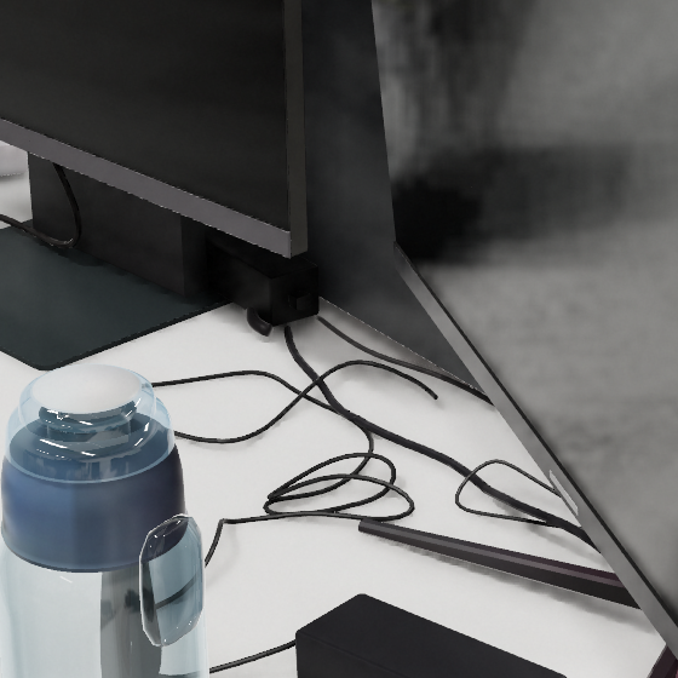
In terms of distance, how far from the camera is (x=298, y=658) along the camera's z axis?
1160 millimetres

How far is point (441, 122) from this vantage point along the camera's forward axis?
48.43 inches

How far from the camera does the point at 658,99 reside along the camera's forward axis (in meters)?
0.887

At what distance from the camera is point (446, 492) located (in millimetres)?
1355

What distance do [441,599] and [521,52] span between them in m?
0.332

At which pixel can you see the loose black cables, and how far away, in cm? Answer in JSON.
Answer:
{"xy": [281, 490], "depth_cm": 133.4}

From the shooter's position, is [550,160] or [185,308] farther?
[185,308]

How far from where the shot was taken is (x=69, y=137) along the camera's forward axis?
1531 mm

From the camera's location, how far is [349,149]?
150.1cm

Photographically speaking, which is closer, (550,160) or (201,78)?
(550,160)

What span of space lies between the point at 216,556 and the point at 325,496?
3.61 inches

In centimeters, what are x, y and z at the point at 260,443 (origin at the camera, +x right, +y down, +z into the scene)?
(-4.8, 6.4, 141.4)

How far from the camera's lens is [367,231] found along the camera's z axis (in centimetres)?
150.5

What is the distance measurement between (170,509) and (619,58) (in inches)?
9.97

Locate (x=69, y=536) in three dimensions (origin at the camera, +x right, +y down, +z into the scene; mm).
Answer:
(-103, 75, 872)

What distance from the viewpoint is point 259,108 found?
137.4 cm

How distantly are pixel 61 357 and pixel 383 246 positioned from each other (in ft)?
0.741

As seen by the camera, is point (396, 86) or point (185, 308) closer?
point (396, 86)
